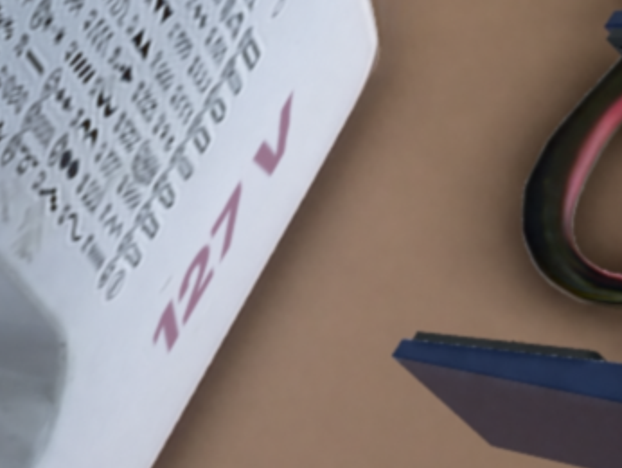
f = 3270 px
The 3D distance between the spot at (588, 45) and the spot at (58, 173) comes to 7.2 inches.
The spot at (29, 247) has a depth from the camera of 21.9 inches.
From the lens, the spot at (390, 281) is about 27.2 inches away.
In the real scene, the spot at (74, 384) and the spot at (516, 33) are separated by 6.0 inches, point to point.
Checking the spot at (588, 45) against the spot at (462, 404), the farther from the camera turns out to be the spot at (588, 45).
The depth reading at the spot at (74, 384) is 23.8 inches.
